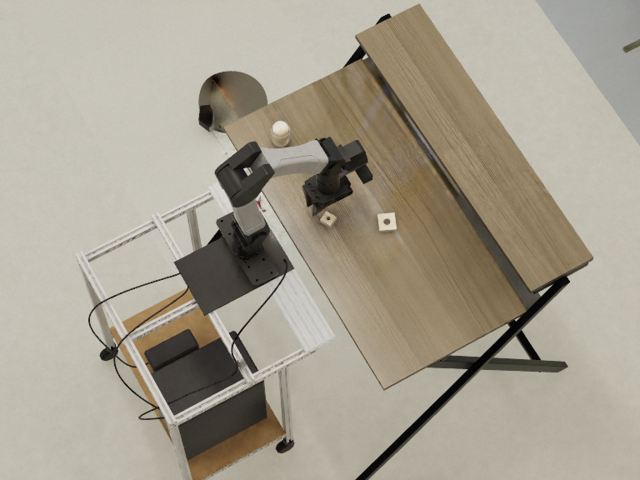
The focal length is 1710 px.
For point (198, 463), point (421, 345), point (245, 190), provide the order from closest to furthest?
point (245, 190) → point (421, 345) → point (198, 463)

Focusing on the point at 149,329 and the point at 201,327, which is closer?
the point at 149,329

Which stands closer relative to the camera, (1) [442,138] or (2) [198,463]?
(1) [442,138]

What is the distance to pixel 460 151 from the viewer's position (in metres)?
4.127

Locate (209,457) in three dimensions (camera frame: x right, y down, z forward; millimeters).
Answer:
(-293, 578, 4528)

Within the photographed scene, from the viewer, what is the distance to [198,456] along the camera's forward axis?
4.530 meters

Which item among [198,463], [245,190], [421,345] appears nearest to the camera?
[245,190]

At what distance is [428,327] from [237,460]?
757 millimetres

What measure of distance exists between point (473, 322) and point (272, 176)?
2.116 ft

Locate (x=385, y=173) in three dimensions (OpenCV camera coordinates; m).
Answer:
(0.163, -0.165, 4.253)

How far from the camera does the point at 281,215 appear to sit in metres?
4.208

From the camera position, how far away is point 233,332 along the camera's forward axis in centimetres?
434.8

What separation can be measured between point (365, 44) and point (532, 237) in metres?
0.654

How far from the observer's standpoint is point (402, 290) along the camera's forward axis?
4127 millimetres

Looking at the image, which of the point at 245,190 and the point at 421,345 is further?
the point at 421,345

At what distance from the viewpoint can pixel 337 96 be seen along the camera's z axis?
434.1cm

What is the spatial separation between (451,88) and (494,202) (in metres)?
0.323

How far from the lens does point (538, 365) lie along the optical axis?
4.616 meters

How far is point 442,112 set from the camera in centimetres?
416.9

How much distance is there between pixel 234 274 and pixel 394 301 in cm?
39.4

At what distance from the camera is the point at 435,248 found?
4.170m

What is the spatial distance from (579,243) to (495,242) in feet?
0.648

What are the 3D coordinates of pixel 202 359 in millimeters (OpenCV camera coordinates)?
(-296, 303, 4320)
